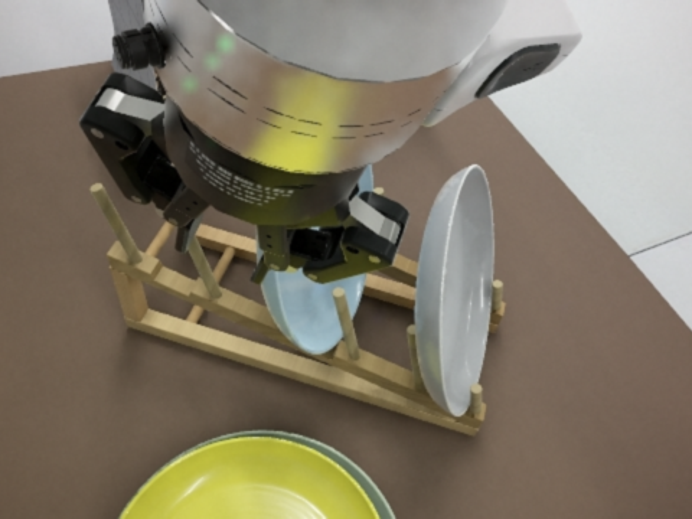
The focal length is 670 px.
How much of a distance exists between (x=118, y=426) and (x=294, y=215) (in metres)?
0.348

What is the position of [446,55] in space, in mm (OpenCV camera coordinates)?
(22, -45, 146)

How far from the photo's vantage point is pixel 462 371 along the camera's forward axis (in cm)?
53.0

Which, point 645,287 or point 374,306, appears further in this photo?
point 645,287

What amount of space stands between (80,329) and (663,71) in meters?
0.776

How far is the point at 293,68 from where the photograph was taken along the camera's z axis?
0.142 metres

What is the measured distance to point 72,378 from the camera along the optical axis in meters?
0.528

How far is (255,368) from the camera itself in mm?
547

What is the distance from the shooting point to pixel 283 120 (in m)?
0.160

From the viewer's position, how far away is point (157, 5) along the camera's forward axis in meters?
0.157

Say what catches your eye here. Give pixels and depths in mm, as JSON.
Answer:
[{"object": "wooden plate rack", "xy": [376, 374], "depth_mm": 498}, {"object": "light grey plate", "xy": [453, 300], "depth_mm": 523}]

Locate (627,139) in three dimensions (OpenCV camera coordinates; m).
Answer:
(0.331, -0.141, 0.776)

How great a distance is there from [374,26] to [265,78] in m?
0.029

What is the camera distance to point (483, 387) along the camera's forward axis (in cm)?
55.4

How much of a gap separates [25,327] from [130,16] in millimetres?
301

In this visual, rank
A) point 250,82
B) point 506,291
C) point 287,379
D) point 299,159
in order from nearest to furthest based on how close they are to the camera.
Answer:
point 250,82 < point 299,159 < point 287,379 < point 506,291

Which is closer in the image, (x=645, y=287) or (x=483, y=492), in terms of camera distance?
(x=483, y=492)

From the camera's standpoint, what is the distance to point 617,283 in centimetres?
63.6
